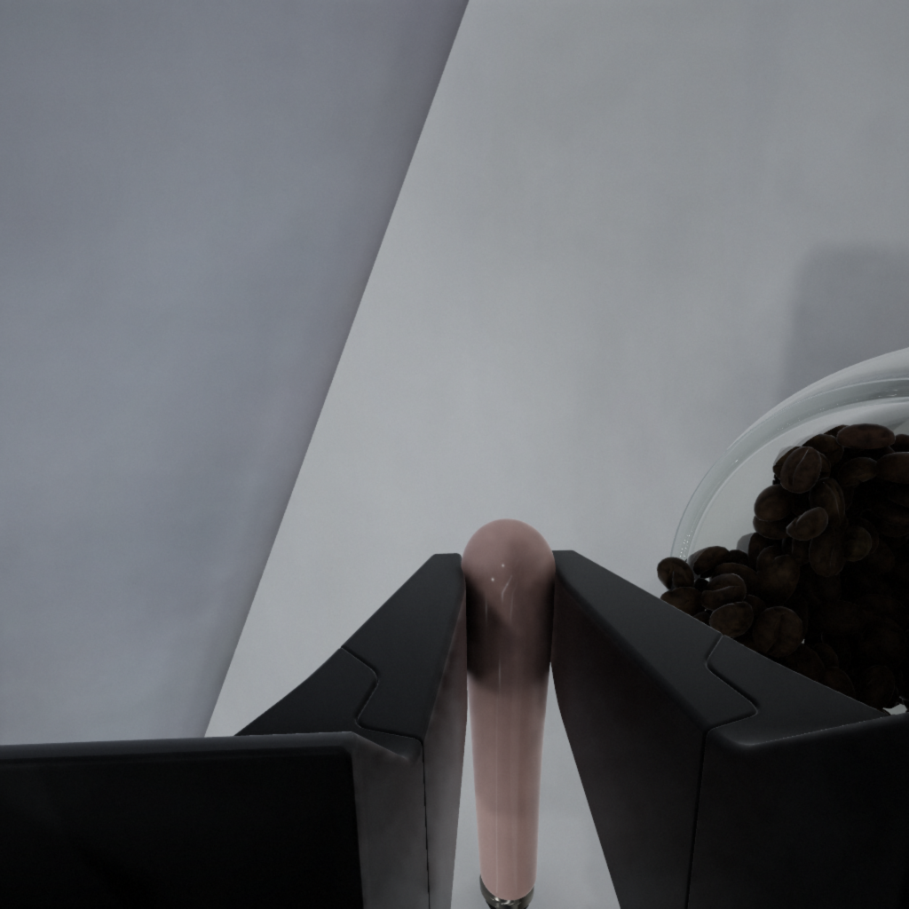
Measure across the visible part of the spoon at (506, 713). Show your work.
Physical size ≈ 1.0 cm
Endpoints: (469, 713), (545, 713)
Size in pixels = 545 - 469 = 76 px
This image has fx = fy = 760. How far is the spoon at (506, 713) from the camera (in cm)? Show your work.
Depth = focal length × physical size / size in pixels = 760 × 1.0 / 76 = 10.0 cm
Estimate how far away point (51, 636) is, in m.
0.416
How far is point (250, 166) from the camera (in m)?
0.288
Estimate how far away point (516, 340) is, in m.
0.281
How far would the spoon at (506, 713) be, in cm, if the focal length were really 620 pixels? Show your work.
Depth = focal length × physical size / size in pixels = 620 × 1.0 / 76 = 8.2 cm
